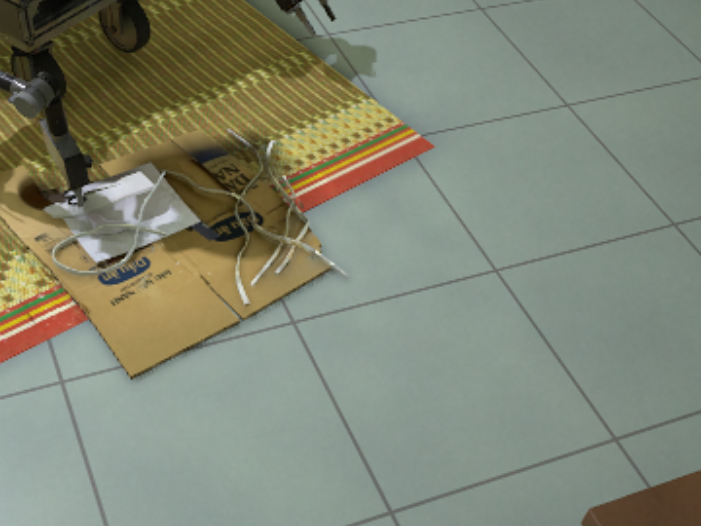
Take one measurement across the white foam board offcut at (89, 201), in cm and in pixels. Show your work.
Real size ≈ 24.9 cm
Endpoints: (52, 217), (147, 178)
Apparent size = √((147 - 52)² + (217 - 178)²) = 103 px
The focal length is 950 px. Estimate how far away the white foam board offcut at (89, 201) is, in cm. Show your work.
Depth = focal length · real size / apparent size = 950 · 24.9 / 103 = 229.7 cm
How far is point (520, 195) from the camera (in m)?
2.356
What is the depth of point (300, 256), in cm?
216.1
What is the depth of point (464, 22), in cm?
282.5
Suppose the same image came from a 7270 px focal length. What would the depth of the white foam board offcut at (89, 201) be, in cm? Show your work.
Depth = focal length · real size / apparent size = 7270 · 24.9 / 103 = 1757.5 cm
